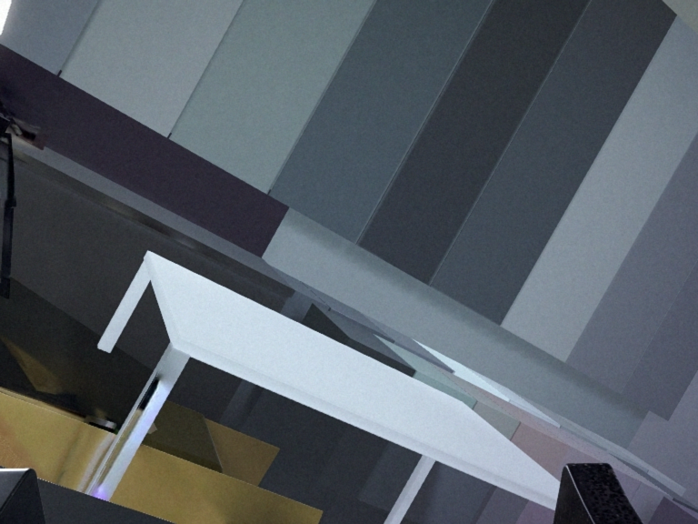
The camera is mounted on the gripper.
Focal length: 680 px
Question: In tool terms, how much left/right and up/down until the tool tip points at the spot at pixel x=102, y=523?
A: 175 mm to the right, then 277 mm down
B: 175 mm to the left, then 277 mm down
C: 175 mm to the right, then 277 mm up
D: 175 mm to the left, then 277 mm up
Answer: B

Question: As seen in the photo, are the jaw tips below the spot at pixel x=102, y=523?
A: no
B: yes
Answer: A

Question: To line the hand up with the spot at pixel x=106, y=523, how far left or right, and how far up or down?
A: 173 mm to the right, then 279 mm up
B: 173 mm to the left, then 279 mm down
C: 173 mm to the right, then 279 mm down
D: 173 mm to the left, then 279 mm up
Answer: B

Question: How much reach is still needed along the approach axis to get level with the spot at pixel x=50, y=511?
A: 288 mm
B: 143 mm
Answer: A

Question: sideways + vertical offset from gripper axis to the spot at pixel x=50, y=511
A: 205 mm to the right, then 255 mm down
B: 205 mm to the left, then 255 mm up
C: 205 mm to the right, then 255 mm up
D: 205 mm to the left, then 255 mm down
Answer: D

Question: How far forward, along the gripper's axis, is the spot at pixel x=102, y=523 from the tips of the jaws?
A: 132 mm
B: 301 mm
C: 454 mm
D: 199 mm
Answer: B

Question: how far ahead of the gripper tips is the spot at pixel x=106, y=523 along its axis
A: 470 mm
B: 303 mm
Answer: B

